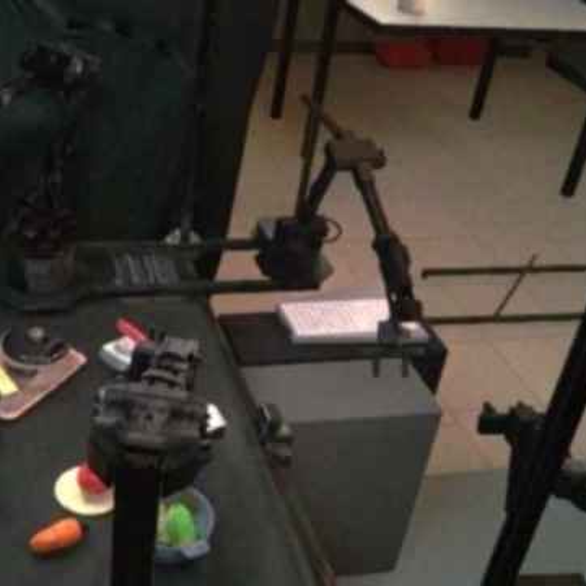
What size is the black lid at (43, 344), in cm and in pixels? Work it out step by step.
Real size ≈ 11.3 cm
Endpoints: (0, 344), (69, 344)
Size in the image = 69 - 0 = 69 px
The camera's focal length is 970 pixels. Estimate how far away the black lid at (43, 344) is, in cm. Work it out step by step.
Distance = focal length * real size / size in the image = 970 * 11.3 / 69 = 158.9 cm
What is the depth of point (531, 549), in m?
2.468
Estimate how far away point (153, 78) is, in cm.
185.1
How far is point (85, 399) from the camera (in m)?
1.603
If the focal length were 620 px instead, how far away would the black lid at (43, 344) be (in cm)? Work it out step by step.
Distance = focal length * real size / size in the image = 620 * 11.3 / 69 = 101.5 cm
